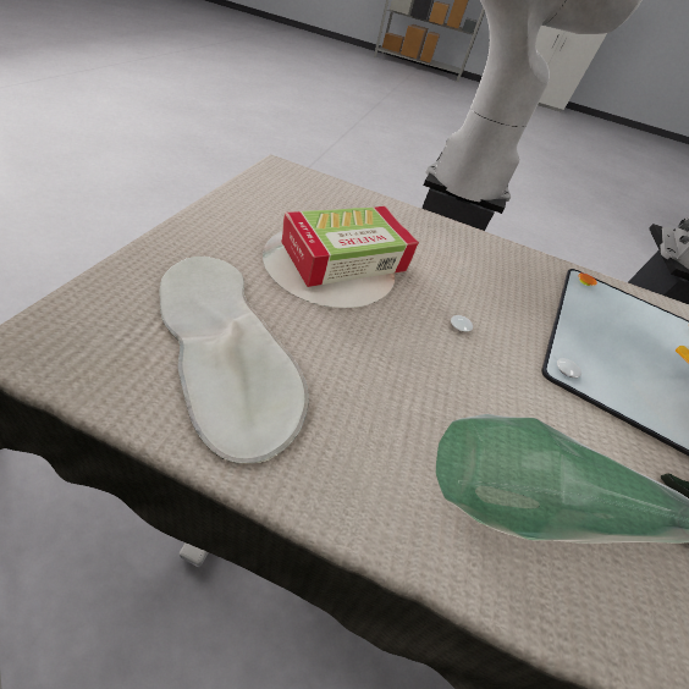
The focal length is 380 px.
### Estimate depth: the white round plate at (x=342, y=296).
About 484 millimeters.

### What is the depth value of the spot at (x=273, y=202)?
About 617 millimeters.

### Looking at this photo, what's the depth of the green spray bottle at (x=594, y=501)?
About 288 millimeters.

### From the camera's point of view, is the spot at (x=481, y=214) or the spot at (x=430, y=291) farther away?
The spot at (x=481, y=214).

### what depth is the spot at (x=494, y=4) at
About 576 millimeters.

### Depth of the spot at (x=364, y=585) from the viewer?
About 304 millimeters.

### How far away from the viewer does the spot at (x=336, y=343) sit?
About 437 millimeters.

